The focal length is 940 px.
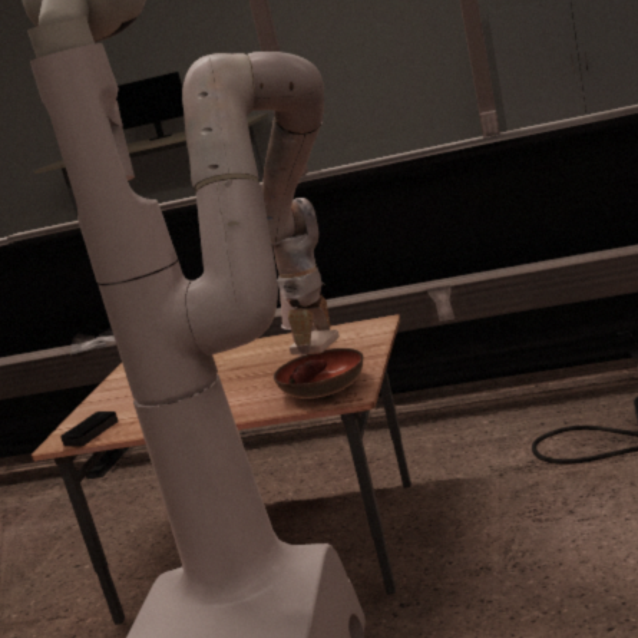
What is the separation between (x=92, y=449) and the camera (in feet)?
6.845

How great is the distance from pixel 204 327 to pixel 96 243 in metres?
0.219

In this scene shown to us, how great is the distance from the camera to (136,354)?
5.181 feet

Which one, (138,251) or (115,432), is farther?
(115,432)

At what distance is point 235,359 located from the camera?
8.052ft

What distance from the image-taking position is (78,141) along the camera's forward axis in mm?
1489

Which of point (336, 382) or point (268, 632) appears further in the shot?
point (336, 382)

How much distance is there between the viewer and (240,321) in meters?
1.550

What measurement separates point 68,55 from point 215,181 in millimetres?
297

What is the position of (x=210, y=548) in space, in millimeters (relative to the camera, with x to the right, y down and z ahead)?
(-192, 405, 1656)

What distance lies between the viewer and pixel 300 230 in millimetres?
1972

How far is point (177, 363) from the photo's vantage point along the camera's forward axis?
5.195 feet

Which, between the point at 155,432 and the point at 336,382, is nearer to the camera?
the point at 155,432

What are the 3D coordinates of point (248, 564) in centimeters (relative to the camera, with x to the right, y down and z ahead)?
(-12.6, 43.9, 167.7)

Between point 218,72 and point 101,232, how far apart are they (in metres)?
0.343

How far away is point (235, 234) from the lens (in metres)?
1.560

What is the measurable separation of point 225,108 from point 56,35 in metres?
0.290

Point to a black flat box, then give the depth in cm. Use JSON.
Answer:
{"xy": [86, 429], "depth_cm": 212.0}
